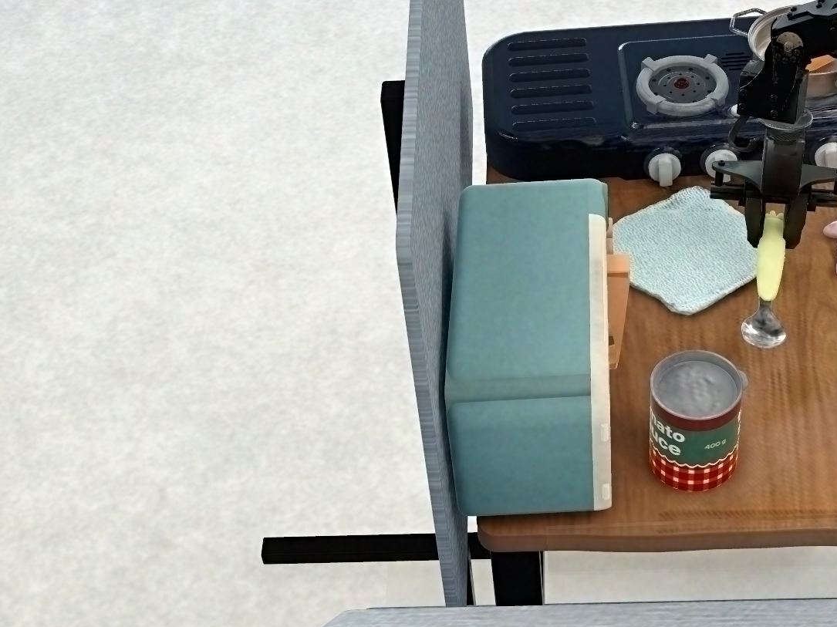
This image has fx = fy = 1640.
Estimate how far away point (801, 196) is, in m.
1.263
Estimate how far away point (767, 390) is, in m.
1.252
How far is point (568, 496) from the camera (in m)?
1.144
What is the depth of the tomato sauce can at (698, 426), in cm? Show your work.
True size ~ 10.3 cm
Opposite edges: (698, 350), (698, 491)
Apparent size = 491 - 350 = 141 px
Distance from the camera = focal length * true size / apparent size = 1640 * 10.3 / 141 = 119.8 cm
